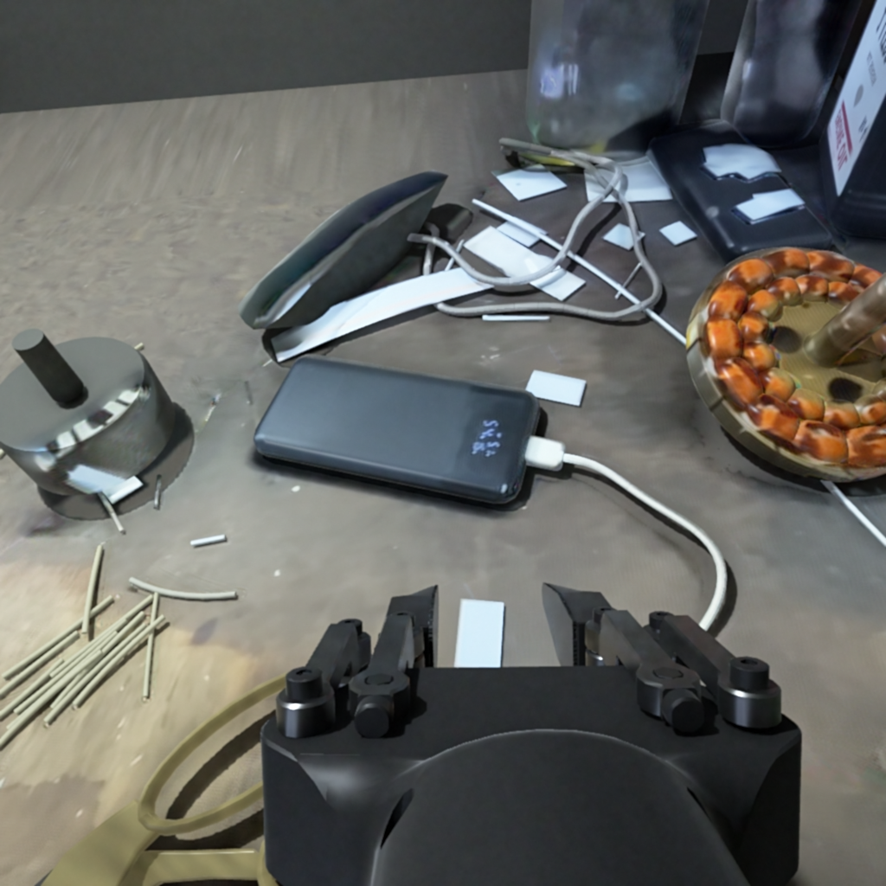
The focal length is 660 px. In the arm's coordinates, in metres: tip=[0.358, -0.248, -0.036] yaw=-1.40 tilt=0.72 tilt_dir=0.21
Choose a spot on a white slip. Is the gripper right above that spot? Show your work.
White slip: at (477, 644)
Going straight down, the gripper lands at: (491, 653)
Offset right in the image ≈ -0.006 m
Offset up in the image ≈ 0.004 m
Image right, in the arm's axes = (cos(yaw), sin(yaw)) = (cos(-1.40), sin(-1.40)) = (0.170, -0.985)
Image up, in the arm's axes = (-sin(yaw), cos(yaw)) = (0.985, 0.170)
Move = offset right * image right + offset up * image up = -0.006 * (0.170, -0.985) + 0.004 * (0.985, 0.170) = (0.003, 0.007) m
Target = tip + move = (0.358, -0.248) + (0.003, 0.007) = (0.361, -0.241) m
Distance to move = sqrt(0.003^2 + 0.007^2) = 0.008 m
Lined up (within 0.02 m)? 0.008 < 0.02, so yes
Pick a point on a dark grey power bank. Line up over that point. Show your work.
Dark grey power bank: at (402, 425)
Going straight down, the gripper lands at: (491, 653)
Offset right in the image ≈ -0.040 m
Offset up in the image ≈ 0.117 m
Image right, in the arm's axes = (cos(yaw), sin(yaw)) = (cos(-1.40), sin(-1.40)) = (0.170, -0.985)
Image up, in the arm's axes = (-sin(yaw), cos(yaw)) = (0.985, 0.170)
Move = offset right * image right + offset up * image up = -0.040 * (0.170, -0.985) + 0.117 * (0.985, 0.170) = (0.108, 0.059) m
Target = tip + move = (0.358, -0.248) + (0.108, 0.059) = (0.466, -0.189) m
Distance to move = sqrt(0.108^2 + 0.059^2) = 0.123 m
Lined up already (within 0.02 m)? 0.123 >= 0.02, so no
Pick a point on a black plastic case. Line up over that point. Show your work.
Black plastic case: at (730, 244)
Going straight down, the gripper lands at: (491, 653)
Offset right in the image ≈ 0.160 m
Offset up in the image ≈ 0.241 m
Image right, in the arm's axes = (cos(yaw), sin(yaw)) = (cos(-1.40), sin(-1.40)) = (0.170, -0.985)
Image up, in the arm's axes = (-sin(yaw), cos(yaw)) = (0.985, 0.170)
Move = offset right * image right + offset up * image up = 0.160 * (0.170, -0.985) + 0.241 * (0.985, 0.170) = (0.265, -0.117) m
Target = tip + move = (0.358, -0.248) + (0.265, -0.117) = (0.623, -0.365) m
Distance to move = sqrt(0.265^2 + (-0.117)^2) = 0.290 m
Lined up already (within 0.02 m)? 0.290 >= 0.02, so no
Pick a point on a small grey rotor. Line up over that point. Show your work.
Small grey rotor: at (67, 398)
Going straight down, the gripper lands at: (491, 653)
Offset right in the image ≈ -0.201 m
Offset up in the image ≈ 0.118 m
Image right, in the arm's axes = (cos(yaw), sin(yaw)) = (cos(-1.40), sin(-1.40)) = (0.170, -0.985)
Image up, in the arm's axes = (-sin(yaw), cos(yaw)) = (0.985, 0.170)
Move = offset right * image right + offset up * image up = -0.201 * (0.170, -0.985) + 0.118 * (0.985, 0.170) = (0.082, 0.218) m
Target = tip + move = (0.358, -0.248) + (0.082, 0.218) = (0.440, -0.030) m
Distance to move = sqrt(0.082^2 + 0.218^2) = 0.233 m
Lined up already (within 0.02 m)? 0.233 >= 0.02, so no
